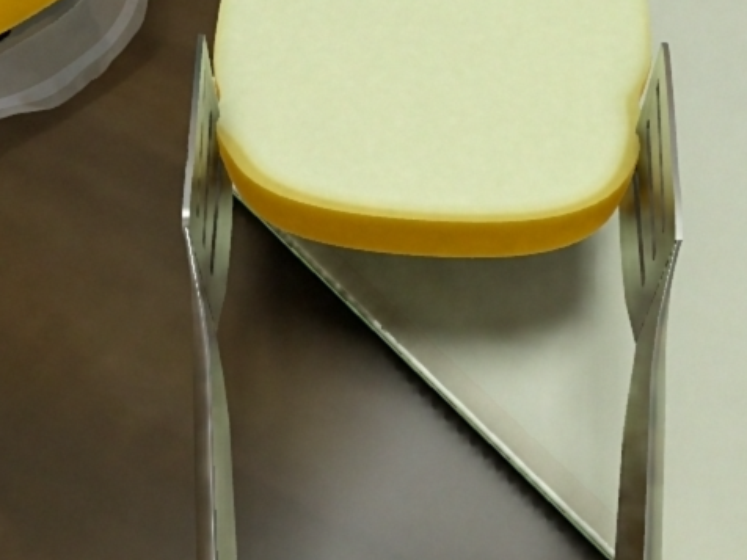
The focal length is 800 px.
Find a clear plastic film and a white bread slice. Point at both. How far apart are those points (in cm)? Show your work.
Clear plastic film: pixel (69, 71), depth ≈ 26.4 cm
White bread slice: pixel (430, 18), depth ≈ 19.9 cm
Gap in the image plane ≈ 11.6 cm
Depth gap = 26.4 − 19.9 = 6.5 cm
Total distance = √(gap in the image plane² + depth gap²) = √(11.6² + 6.5²) = 13.3 cm
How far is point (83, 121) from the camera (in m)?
0.26
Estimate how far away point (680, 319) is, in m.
0.22
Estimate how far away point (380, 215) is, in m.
0.17
